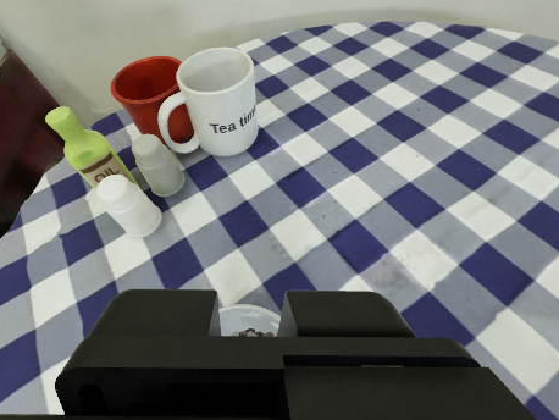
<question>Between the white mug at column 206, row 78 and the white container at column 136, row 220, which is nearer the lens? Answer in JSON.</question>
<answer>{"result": "white container"}</answer>
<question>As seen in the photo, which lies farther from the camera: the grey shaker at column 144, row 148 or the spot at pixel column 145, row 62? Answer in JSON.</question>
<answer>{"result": "spot at pixel column 145, row 62"}</answer>
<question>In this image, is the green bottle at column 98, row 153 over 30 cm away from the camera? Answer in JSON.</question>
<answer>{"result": false}</answer>
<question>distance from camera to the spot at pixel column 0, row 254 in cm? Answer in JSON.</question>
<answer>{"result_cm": 24.4}</answer>
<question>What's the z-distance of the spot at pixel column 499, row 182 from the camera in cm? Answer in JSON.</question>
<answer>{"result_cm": 31.4}</answer>
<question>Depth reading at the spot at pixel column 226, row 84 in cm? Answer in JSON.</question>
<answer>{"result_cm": 31.7}</answer>
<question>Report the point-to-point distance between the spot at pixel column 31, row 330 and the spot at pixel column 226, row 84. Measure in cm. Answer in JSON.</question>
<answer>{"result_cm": 34.1}</answer>
